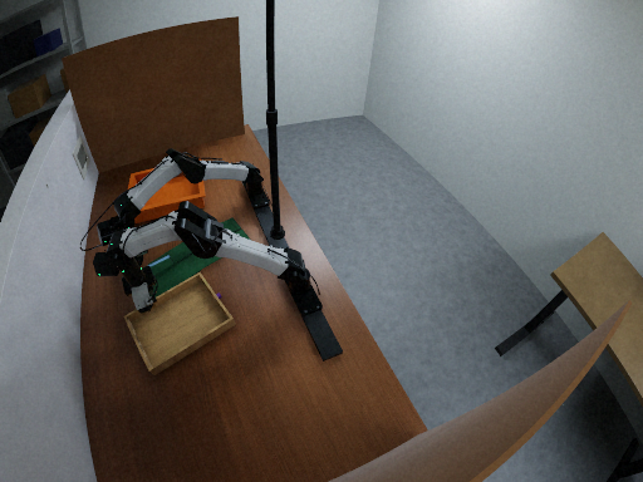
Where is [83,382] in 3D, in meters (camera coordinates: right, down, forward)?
(-0.718, 0.426, 0.692)

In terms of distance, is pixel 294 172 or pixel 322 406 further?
pixel 294 172

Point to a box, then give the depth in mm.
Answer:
(182, 310), 902 mm

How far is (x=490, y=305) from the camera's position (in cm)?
187.2

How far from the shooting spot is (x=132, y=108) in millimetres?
1243

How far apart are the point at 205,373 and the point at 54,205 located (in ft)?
2.560

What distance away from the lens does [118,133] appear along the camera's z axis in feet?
4.234

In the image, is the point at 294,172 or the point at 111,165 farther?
the point at 294,172

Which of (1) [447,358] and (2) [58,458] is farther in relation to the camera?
(1) [447,358]

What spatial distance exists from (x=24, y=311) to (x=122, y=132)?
1.093m

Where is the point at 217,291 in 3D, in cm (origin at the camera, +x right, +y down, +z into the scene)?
(-33.3, 16.3, 96.7)

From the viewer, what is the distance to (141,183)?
2.739 ft

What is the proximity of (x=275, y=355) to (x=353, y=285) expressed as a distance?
3.742 feet

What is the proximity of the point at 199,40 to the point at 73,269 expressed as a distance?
1110mm

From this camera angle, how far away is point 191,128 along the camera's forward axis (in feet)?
4.847

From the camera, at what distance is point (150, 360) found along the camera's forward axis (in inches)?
30.58

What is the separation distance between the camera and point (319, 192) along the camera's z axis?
2521mm

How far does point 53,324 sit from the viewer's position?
0.645 metres
